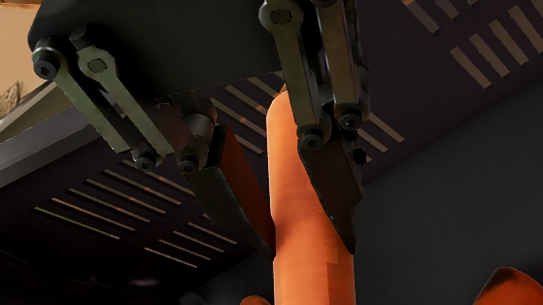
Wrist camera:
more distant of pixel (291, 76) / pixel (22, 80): pixel (22, 80)
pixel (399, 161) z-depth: 56.2 cm
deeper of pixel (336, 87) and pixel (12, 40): pixel (12, 40)
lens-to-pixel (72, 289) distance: 54.5 cm
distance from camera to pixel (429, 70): 48.7 cm
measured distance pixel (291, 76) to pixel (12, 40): 33.9 cm
